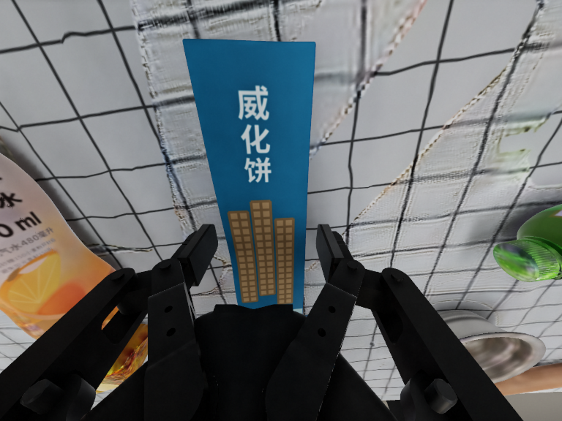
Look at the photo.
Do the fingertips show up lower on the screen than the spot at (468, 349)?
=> No.
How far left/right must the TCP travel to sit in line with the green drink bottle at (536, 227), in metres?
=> Right 0.218 metres.
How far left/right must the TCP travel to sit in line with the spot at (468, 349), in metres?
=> Right 0.267 metres.
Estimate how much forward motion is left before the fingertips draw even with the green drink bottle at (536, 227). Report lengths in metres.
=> About 0.009 metres.
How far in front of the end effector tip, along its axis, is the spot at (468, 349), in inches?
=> About 0.5 inches.
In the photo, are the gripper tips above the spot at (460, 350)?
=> Yes.
